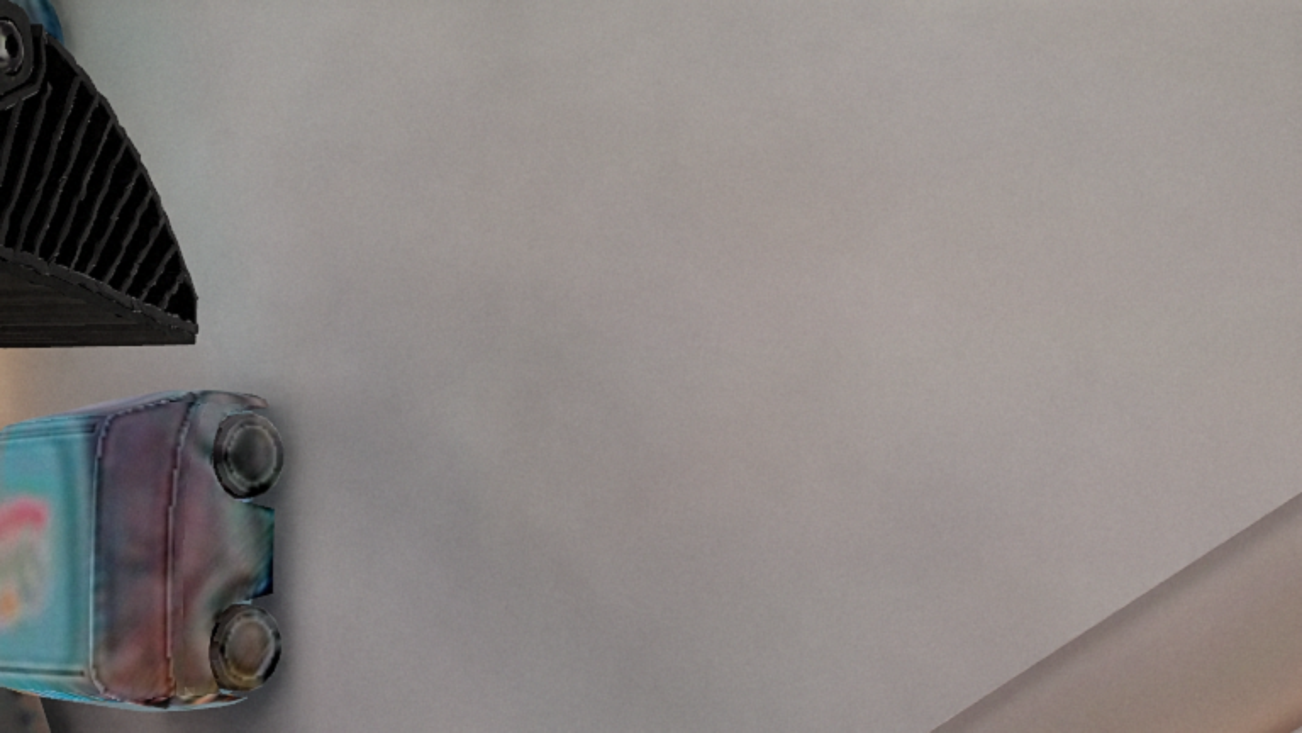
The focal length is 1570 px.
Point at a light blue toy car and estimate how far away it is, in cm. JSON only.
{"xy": [107, 540], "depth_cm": 19.2}
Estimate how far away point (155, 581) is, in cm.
19.6
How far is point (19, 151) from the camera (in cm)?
15.3
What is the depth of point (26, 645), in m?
0.194
